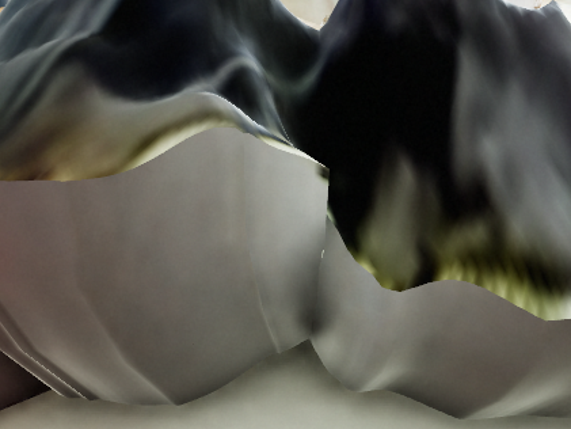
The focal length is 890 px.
- How far into the scene is pixel (267,304), counting from the camera?
- 25.2 centimetres
- what is distance between pixel (501,316) and pixel (82,76)
- 12.2 centimetres
- Camera distance of pixel (82,76)?
- 21.9 centimetres
- Does pixel (501,316) fall at a range of less than 17 centimetres from the camera?
- no
- Let me know the depth of pixel (535,177).
- 24.5 centimetres
